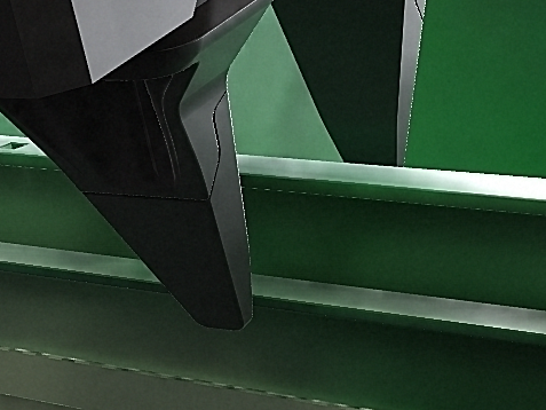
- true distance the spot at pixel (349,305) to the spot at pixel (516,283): 33 millimeters
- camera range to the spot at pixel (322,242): 329 millimeters
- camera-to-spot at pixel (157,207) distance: 288 millimeters
